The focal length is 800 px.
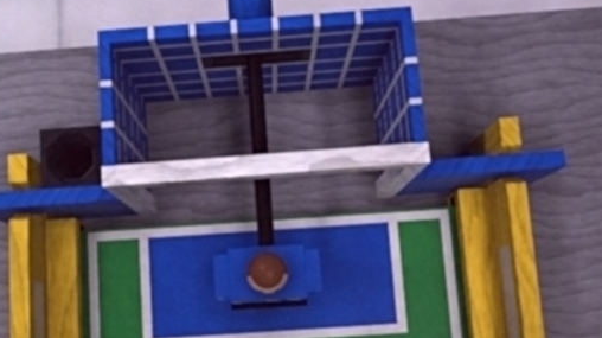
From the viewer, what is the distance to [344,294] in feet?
0.905

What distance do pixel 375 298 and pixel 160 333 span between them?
2.93 inches

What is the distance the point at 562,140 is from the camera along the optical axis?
0.299m

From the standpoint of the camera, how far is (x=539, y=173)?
26.7cm

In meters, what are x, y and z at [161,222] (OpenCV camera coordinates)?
(-0.051, 0.019, 0.288)

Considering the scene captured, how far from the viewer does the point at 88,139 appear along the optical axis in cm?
25.2

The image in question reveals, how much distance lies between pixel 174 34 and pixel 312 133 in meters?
0.082

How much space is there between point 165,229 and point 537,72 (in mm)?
148

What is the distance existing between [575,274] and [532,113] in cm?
6.0

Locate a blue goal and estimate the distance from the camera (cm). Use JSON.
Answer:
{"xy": [81, 171], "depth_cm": 28.6}

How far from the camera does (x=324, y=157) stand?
225 mm

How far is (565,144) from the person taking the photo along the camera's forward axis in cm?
29.9

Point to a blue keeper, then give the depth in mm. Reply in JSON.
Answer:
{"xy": [289, 267], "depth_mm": 237}

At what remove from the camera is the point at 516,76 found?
30.2 centimetres

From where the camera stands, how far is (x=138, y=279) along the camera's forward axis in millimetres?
274

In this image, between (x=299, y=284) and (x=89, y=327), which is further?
(x=89, y=327)

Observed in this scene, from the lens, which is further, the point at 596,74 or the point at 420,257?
the point at 596,74

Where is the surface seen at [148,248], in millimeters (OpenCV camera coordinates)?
(-53, 28, 276)

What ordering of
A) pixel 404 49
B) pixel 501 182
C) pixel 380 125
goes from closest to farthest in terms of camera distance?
pixel 404 49 → pixel 501 182 → pixel 380 125
